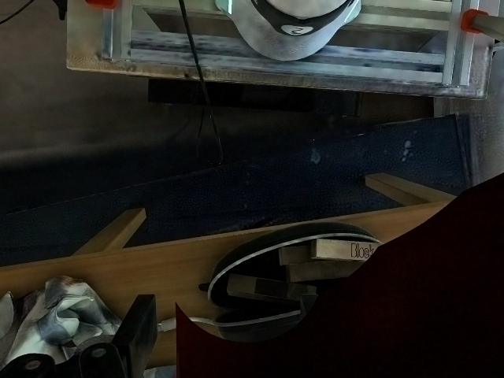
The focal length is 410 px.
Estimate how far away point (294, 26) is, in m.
0.42
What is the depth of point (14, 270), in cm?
37.7
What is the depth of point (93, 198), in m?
0.90
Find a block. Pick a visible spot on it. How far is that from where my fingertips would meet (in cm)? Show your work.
Where the fingertips would meet: at (228, 307), depth ≈ 18.3 cm
Block: at (335, 253), depth ≈ 32.7 cm
Forward = object depth - fingertip depth = 32.7 - 18.3 = 14.4 cm
Right of the fingertips ≈ 7.6 cm
Down from the fingertips ≈ -0.2 cm
Total distance = √(forward² + right² + down²) = √(14.4² + 7.6² + (-0.2)²) = 16.3 cm
